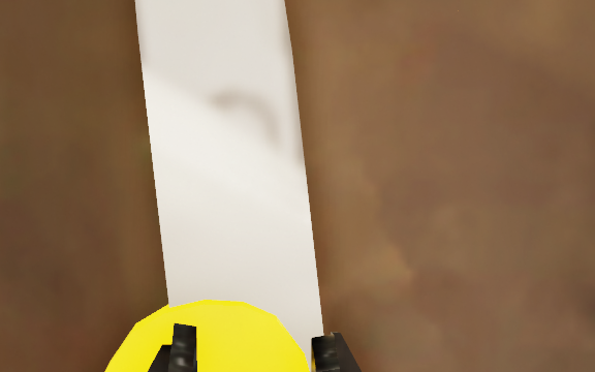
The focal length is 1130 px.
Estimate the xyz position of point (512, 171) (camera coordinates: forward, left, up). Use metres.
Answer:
(0.147, -0.028, 0.002)

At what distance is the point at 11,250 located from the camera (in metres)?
0.146

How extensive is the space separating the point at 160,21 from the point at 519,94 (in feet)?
0.156

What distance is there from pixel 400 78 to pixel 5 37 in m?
0.051

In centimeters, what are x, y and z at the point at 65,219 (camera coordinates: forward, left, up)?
(14.6, 3.0, -0.4)

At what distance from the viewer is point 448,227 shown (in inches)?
5.79

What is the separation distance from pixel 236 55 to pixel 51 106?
28 mm

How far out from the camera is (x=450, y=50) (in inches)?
5.75

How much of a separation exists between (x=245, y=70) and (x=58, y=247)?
35 mm

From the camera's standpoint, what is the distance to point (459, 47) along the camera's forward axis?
14.6cm

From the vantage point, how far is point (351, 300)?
0.147 m

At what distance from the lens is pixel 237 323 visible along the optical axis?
5.18 inches

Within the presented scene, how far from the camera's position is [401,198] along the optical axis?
14.7cm

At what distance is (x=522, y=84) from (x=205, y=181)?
4.4cm

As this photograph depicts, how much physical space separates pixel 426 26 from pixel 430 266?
0.101 ft

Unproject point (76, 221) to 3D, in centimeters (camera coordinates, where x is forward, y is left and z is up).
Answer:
(14.6, 2.9, -0.5)

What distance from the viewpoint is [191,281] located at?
0.440 ft

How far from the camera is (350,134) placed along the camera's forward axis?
14.6cm
